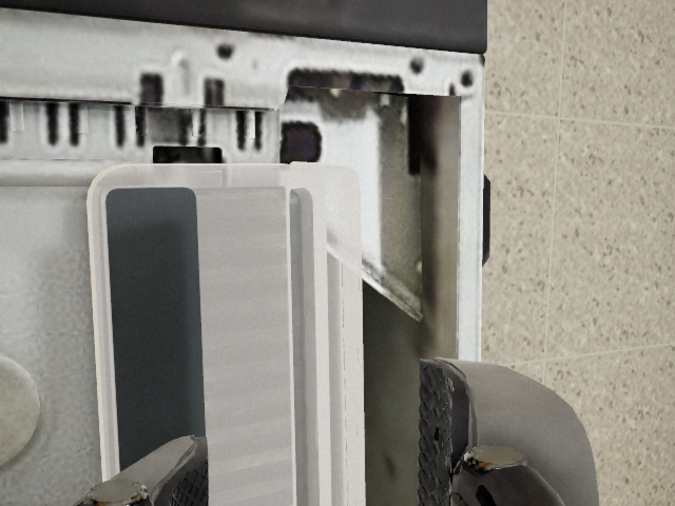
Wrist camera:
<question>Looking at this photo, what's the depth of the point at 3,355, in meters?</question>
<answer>About 0.178 m from the camera.</answer>
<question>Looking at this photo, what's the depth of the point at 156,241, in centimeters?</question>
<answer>Depth: 18.0 cm.</answer>
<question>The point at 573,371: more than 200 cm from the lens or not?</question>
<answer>no</answer>
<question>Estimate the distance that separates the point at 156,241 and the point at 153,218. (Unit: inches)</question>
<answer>The distance is about 0.2 in.</answer>
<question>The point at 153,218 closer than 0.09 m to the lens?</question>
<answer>no</answer>
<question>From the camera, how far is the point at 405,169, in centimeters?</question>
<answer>25.3 cm from the camera.</answer>
